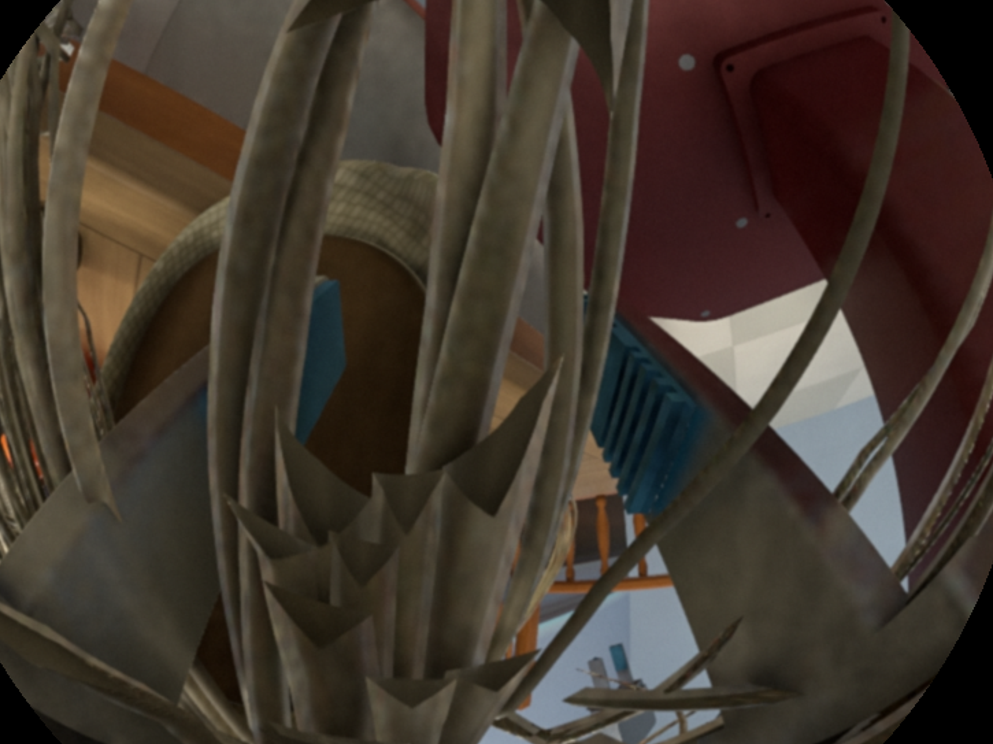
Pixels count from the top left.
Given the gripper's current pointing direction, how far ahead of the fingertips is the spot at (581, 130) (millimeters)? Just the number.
198
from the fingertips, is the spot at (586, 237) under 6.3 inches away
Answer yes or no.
No.
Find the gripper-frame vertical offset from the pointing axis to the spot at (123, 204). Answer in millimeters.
up: 51
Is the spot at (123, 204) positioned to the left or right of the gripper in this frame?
left
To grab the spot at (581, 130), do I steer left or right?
right
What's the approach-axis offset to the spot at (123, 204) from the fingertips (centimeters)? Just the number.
10.5
